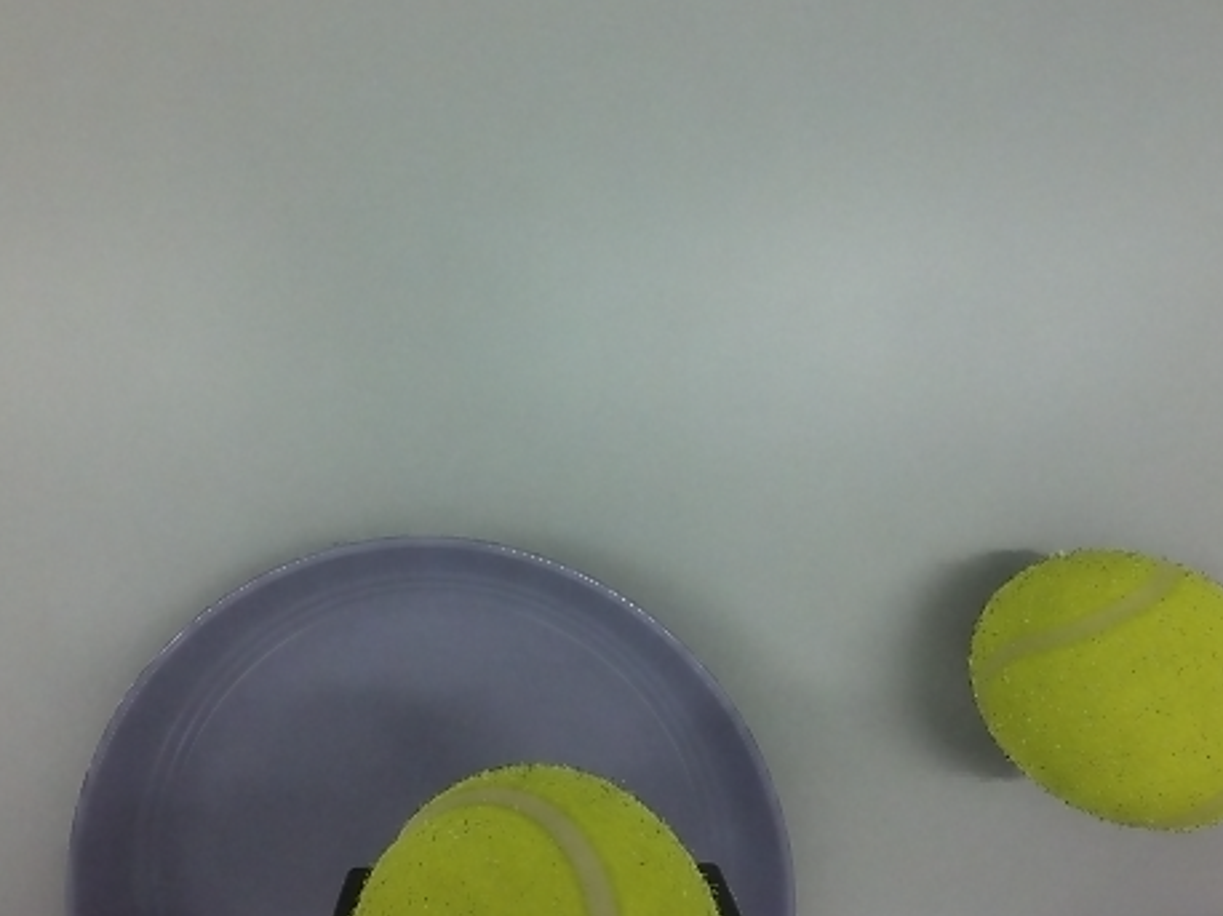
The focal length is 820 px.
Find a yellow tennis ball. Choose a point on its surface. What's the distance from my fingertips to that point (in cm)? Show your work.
Where the fingertips would meet: at (532, 897), depth ≈ 17.1 cm
Yellow tennis ball: at (1160, 693), depth ≈ 18.2 cm
Ahead = object depth − fingertip depth = 18.2 − 17.1 = 1.1 cm
Right of the fingertips ≈ 14.0 cm
Down from the fingertips ≈ -3.9 cm
Total distance = √(ahead² + right² + down²) = √(1.1² + 14.0² + (-3.9)²) = 14.6 cm
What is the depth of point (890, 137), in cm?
24.7
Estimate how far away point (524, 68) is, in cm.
25.1
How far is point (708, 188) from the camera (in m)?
0.249
